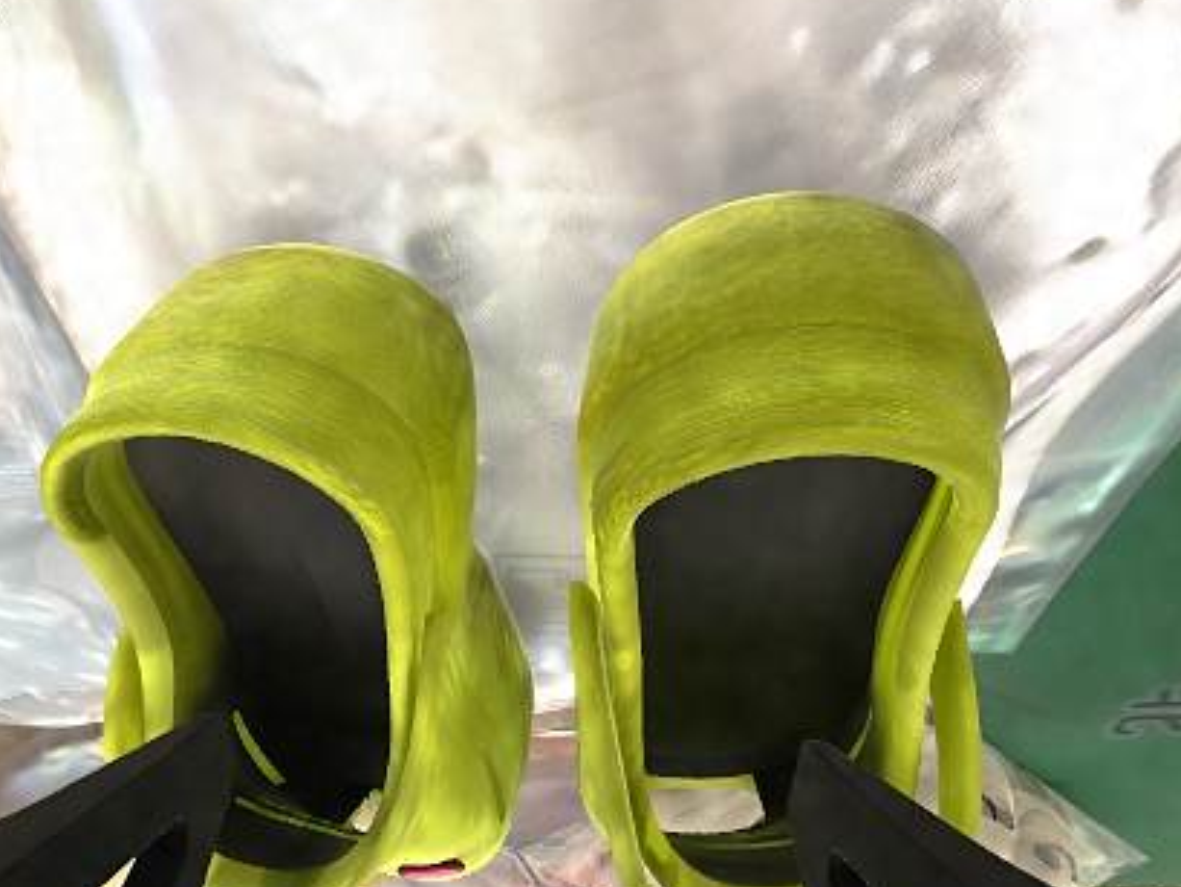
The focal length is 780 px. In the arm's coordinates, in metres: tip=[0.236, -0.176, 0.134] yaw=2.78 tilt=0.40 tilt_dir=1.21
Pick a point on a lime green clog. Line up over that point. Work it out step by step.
Lime green clog: at (720, 446)
Going straight down, the gripper lands at: (528, 277)
Gap right in the picture: about 0.034 m
Gap up in the picture: about 0.016 m, ignoring height (the point only appears below the landing spot because of the viewpoint)
Picture right, in the arm's axes = (cos(yaw), sin(yaw)) = (cos(2.78), sin(2.78)) = (-0.935, 0.354)
Picture up, in the arm's axes = (-sin(yaw), cos(yaw)) = (-0.354, -0.935)
Move = gap right * picture right + gap up * picture up = 0.034 * (-0.935, 0.354) + 0.016 * (-0.354, -0.935) = (-0.037, -0.003) m
Target = tip + move = (0.236, -0.176) + (-0.037, -0.003) = (0.199, -0.179) m
Distance to move = sqrt((-0.037)^2 + (-0.003)^2) = 0.037 m
Lined up before moving (within 0.02 m)? 0.037 >= 0.02, so no
